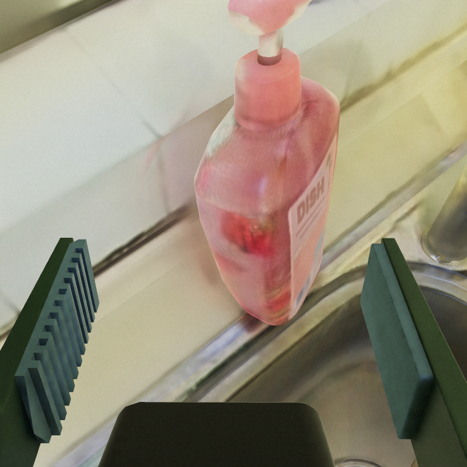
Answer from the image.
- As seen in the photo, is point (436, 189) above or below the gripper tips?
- In the photo, point (436, 189) is above the gripper tips.
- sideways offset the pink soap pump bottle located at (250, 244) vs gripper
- Around 1.2 cm right.
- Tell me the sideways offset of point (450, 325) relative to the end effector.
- Something like 20.4 cm right.
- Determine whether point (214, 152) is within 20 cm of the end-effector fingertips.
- Yes.
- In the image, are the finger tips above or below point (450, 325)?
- In the image, the finger tips are above point (450, 325).
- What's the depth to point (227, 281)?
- Estimated at 37.5 cm.
